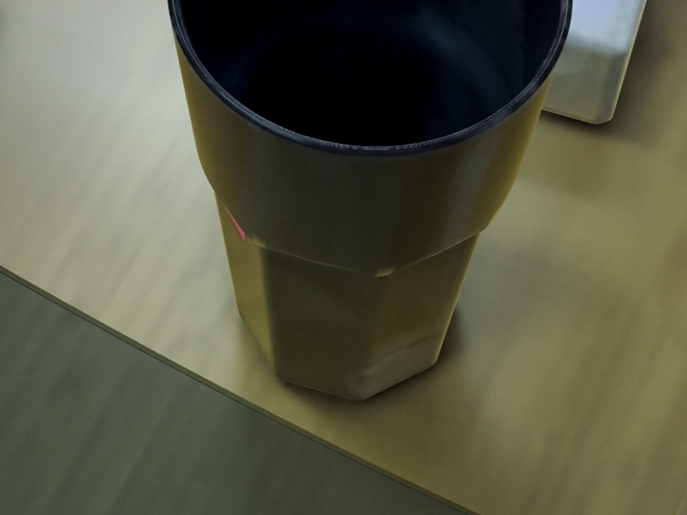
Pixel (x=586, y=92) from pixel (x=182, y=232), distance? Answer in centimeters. approx 11.0 centimeters
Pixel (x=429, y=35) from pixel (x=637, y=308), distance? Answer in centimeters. approx 10.1 centimeters
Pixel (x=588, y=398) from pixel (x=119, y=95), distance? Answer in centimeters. approx 14.7 centimeters
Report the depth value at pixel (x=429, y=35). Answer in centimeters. Its depth is about 41.9 centimeters.
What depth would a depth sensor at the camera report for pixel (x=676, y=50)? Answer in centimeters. Around 51.7 centimeters.
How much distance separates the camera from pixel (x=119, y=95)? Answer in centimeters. It's about 50.4 centimeters away.
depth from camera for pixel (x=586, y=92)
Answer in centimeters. Somewhere near 49.0 centimeters.
